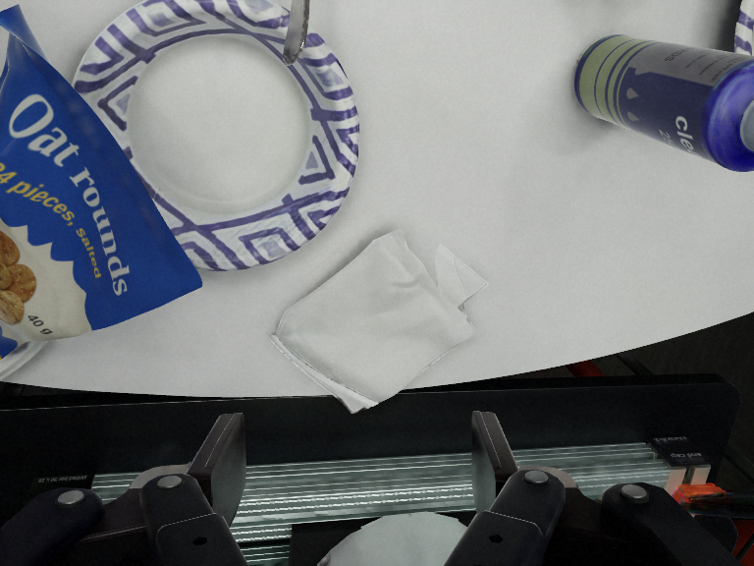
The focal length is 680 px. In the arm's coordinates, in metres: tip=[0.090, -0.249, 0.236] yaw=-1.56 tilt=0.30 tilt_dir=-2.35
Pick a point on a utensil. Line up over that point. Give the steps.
Utensil: pixel (301, 22)
Going straight down, the gripper lands at: (282, 189)
Gap right in the image ~ 0.005 m
Gap up in the image ~ 0.101 m
Image right, in the arm's axes = (cos(yaw), sin(yaw)) = (cos(-1.56), sin(-1.56)) = (0.011, -1.000)
Image up, in the arm's axes = (-sin(yaw), cos(yaw)) = (1.000, 0.011)
Move = gap right * image right + gap up * image up = 0.005 * (0.011, -1.000) + 0.101 * (1.000, 0.011) = (0.101, -0.004) m
Target = tip + move = (0.090, -0.249) + (0.101, -0.004) = (0.191, -0.253) m
Distance to move = sqrt(0.101**2 + (-0.004)**2) = 0.101 m
Lined up to begin with (within 0.02 m)? 0.101 >= 0.02, so no
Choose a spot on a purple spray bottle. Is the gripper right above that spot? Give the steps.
Purple spray bottle: pixel (687, 89)
Going straight down, the gripper lands at: (282, 189)
Gap right in the image ~ 0.187 m
Gap up in the image ~ 0.070 m
Image right, in the arm's axes = (cos(yaw), sin(yaw)) = (cos(-1.56), sin(-1.56)) = (0.011, -1.000)
Image up, in the arm's axes = (-sin(yaw), cos(yaw)) = (1.000, 0.011)
Move = gap right * image right + gap up * image up = 0.187 * (0.011, -1.000) + 0.070 * (1.000, 0.011) = (0.072, -0.186) m
Target = tip + move = (0.090, -0.249) + (0.072, -0.186) = (0.162, -0.435) m
Distance to move = sqrt(0.072**2 + (-0.186)**2) = 0.199 m
Lined up (within 0.02 m)? 0.199 >= 0.02, so no
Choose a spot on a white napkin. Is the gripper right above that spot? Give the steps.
White napkin: pixel (375, 323)
Going straight down, the gripper lands at: (282, 189)
Gap right in the image ~ 0.057 m
Gap up in the image ~ -0.096 m
Image right, in the arm's axes = (cos(yaw), sin(yaw)) = (cos(-1.56), sin(-1.56)) = (0.011, -1.000)
Image up, in the arm's axes = (-sin(yaw), cos(yaw)) = (1.000, 0.011)
Move = gap right * image right + gap up * image up = 0.057 * (0.011, -1.000) + (-0.096) * (1.000, 0.011) = (-0.095, -0.058) m
Target = tip + move = (0.090, -0.249) + (-0.095, -0.058) = (-0.005, -0.307) m
Distance to move = sqrt((-0.095)**2 + (-0.058)**2) = 0.111 m
Lined up (within 0.02 m)? 0.111 >= 0.02, so no
